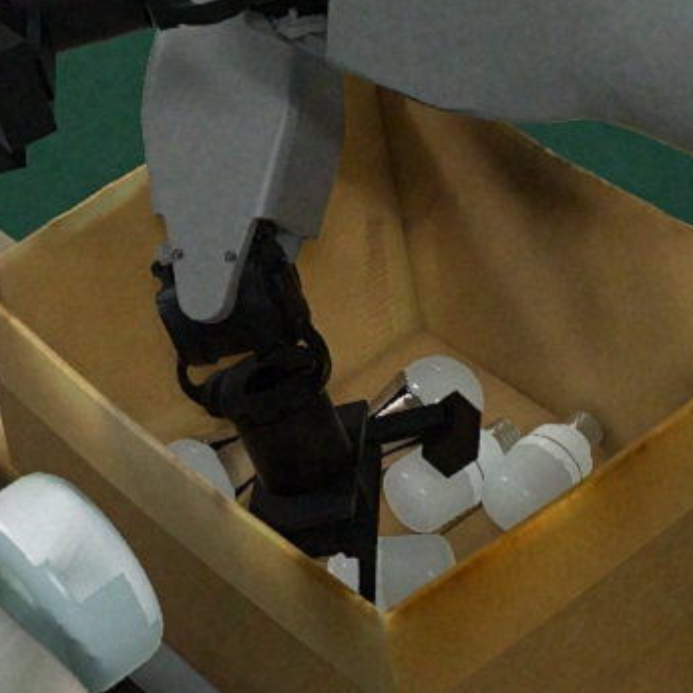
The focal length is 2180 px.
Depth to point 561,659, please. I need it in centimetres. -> 112 centimetres
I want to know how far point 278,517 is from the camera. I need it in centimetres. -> 124 centimetres
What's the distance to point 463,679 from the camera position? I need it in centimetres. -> 107 centimetres
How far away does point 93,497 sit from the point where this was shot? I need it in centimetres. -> 125 centimetres
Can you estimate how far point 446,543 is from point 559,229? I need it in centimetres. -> 20 centimetres
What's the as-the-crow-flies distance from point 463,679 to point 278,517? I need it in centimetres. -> 21 centimetres
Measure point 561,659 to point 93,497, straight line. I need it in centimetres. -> 30 centimetres
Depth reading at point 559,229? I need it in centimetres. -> 129 centimetres
